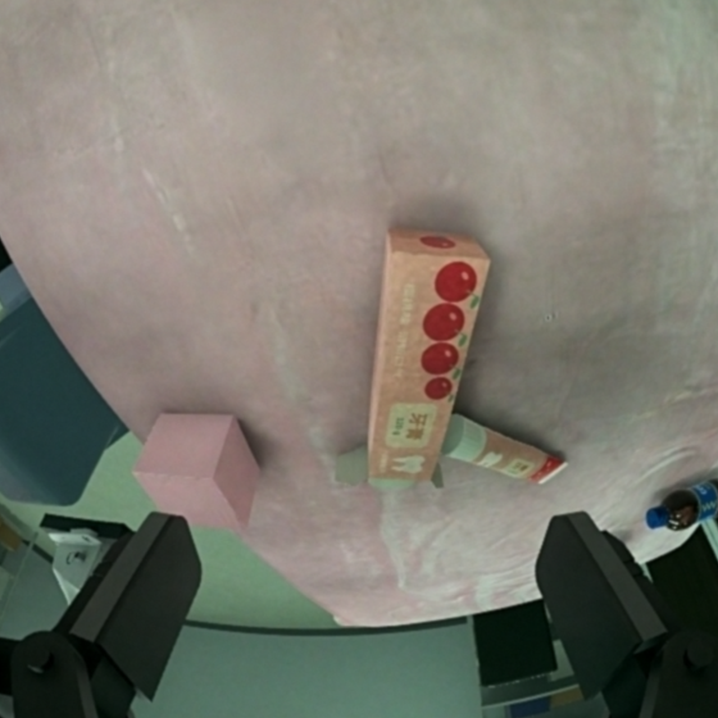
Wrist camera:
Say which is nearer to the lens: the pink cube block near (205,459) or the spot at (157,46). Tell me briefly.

The spot at (157,46) is in front.

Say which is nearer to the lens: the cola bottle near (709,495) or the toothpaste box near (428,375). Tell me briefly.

The toothpaste box is in front.

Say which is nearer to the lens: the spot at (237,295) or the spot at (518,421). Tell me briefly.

The spot at (237,295) is in front.

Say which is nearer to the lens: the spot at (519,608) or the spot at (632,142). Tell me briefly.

The spot at (632,142) is in front.

